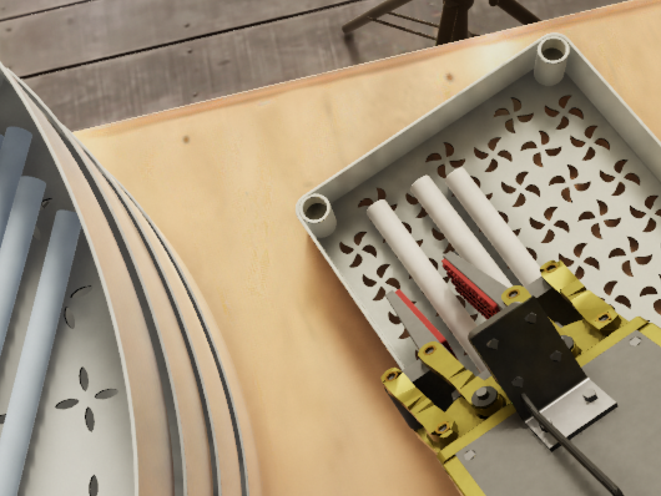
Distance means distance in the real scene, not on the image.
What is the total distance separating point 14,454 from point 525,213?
0.277m

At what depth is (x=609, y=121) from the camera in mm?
454

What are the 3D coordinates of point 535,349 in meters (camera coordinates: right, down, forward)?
(0.071, 0.035, 0.297)

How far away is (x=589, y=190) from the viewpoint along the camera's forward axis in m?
0.446

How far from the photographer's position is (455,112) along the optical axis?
460mm

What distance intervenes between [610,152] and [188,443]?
0.274 meters

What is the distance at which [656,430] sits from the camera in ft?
0.886

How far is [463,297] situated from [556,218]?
68mm

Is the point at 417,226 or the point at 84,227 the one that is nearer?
the point at 84,227

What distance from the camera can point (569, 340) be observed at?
32.4 cm

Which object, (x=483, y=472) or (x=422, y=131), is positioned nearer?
(x=483, y=472)

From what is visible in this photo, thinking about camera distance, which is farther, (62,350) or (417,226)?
(417,226)

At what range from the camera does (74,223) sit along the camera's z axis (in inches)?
12.23

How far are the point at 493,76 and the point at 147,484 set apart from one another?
0.290 meters

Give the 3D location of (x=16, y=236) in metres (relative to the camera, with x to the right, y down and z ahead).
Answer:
(-0.115, -0.004, 0.310)

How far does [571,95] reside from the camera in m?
0.462

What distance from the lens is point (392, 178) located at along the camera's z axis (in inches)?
18.23

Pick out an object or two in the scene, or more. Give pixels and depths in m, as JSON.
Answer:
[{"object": "white tube", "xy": [464, 320], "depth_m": 0.423}]
